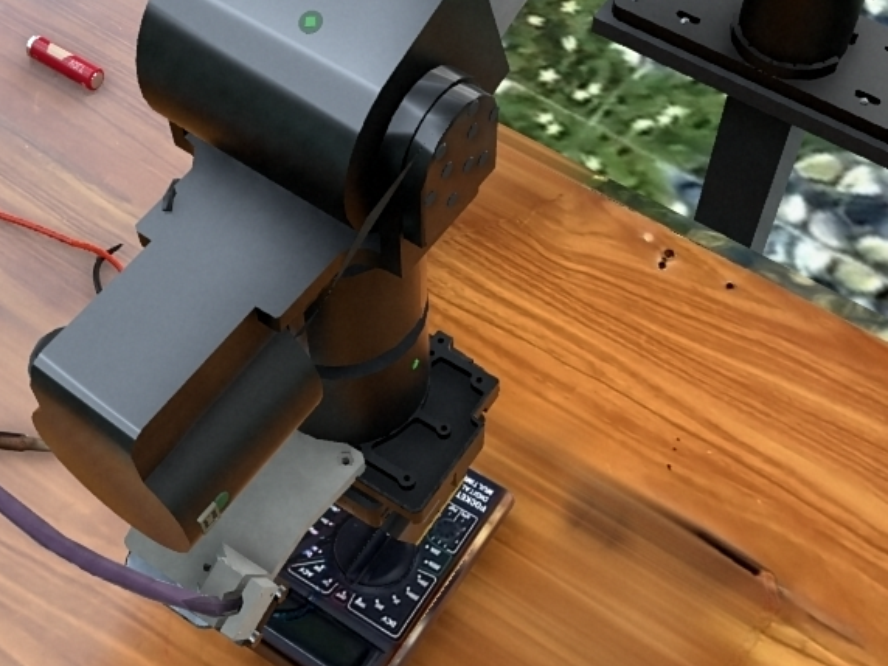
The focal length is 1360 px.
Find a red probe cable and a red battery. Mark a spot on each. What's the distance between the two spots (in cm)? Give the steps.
Red probe cable: pixel (50, 233), depth ≈ 73.1 cm
Red battery: pixel (73, 72), depth ≈ 78.5 cm
Offset in the image plane ≈ 10.0 cm
Depth offset = 78.5 - 73.1 = 5.4 cm
Straight-line distance = √(offset in the image plane² + depth offset²) = √(10.0² + 5.4²) = 11.4 cm
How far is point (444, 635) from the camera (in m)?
0.619
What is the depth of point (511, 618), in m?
0.622
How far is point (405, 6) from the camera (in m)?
0.309
